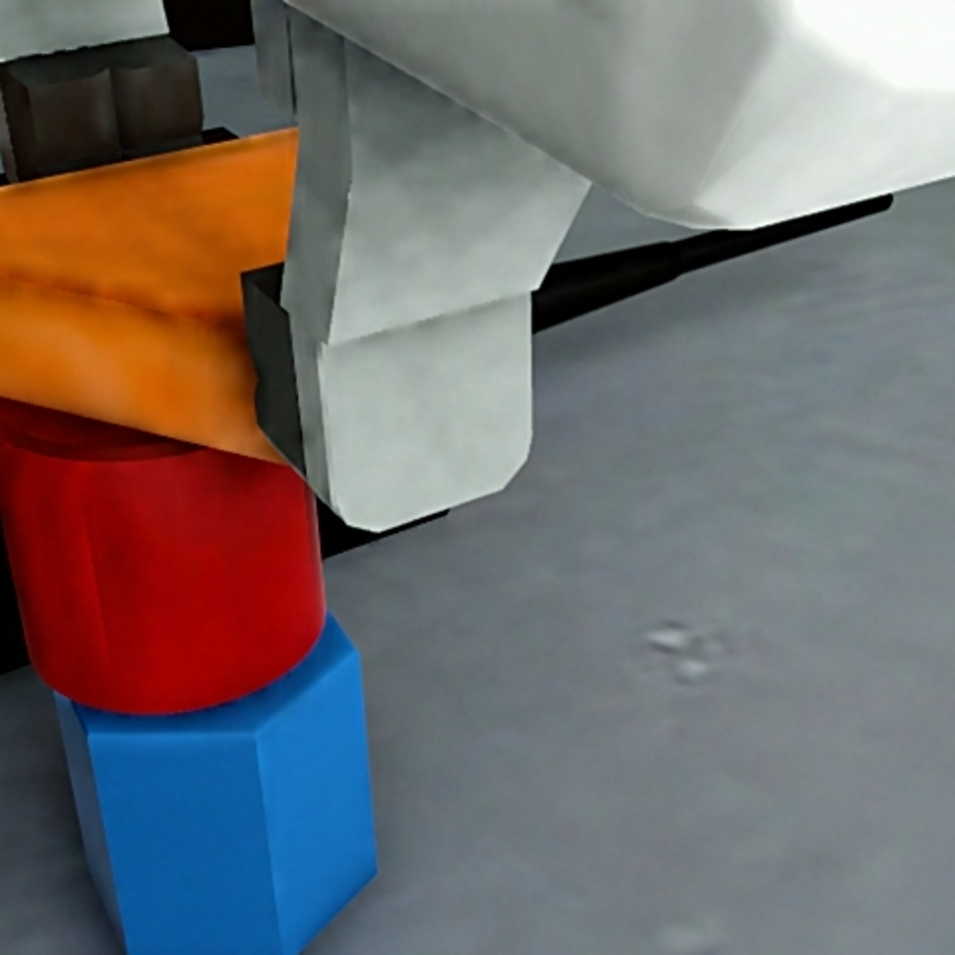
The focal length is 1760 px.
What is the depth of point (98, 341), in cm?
15.7
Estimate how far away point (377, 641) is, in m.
0.24
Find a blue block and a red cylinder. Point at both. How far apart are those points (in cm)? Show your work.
Blue block: pixel (255, 788), depth ~ 17.6 cm
Red cylinder: pixel (207, 550), depth ~ 16.6 cm
Difference in the image plane ~ 2.4 cm
Depth difference = 17.6 - 16.6 = 1.0 cm
Total distance = sqrt(difference in the image plane**2 + depth difference**2) = sqrt(2.4**2 + 1.0**2) = 2.6 cm
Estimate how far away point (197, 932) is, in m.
0.19
